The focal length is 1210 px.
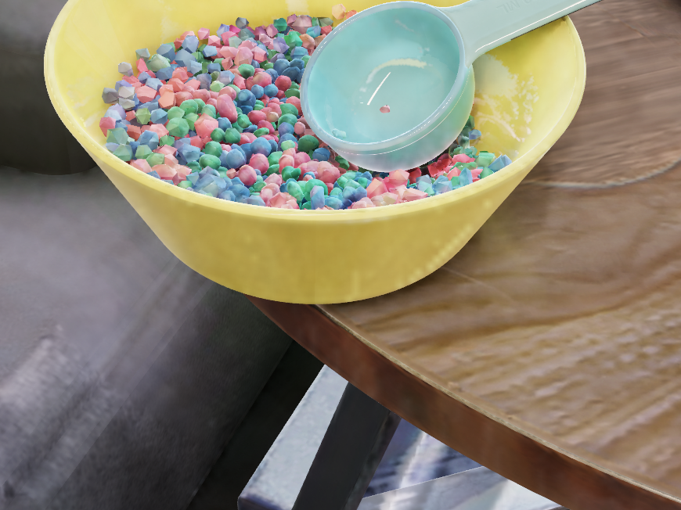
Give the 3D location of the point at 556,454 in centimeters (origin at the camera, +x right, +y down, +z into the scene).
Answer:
(6.5, 6.0, 36.3)

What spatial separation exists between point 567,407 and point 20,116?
3.777 ft

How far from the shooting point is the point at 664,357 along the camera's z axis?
1.280 feet

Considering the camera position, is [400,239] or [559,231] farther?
[559,231]

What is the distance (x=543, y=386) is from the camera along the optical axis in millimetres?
380

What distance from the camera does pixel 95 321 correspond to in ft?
4.309

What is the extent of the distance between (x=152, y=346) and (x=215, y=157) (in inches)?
38.15

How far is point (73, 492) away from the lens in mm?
1234

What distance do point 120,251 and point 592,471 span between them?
1.076m

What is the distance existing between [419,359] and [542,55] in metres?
0.116

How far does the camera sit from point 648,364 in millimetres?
388

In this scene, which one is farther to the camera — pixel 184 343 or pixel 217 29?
pixel 184 343

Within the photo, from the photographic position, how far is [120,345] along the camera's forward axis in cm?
132.0

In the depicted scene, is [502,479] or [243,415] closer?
[502,479]

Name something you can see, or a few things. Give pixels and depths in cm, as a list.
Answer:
- teal scoop (343, 70): 44.7 cm
- colored pebbles (236, 49): 45.2 cm

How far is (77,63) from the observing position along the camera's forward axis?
405 mm

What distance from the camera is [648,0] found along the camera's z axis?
550 mm

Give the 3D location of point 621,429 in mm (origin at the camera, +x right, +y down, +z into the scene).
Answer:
(85, 53, 368)
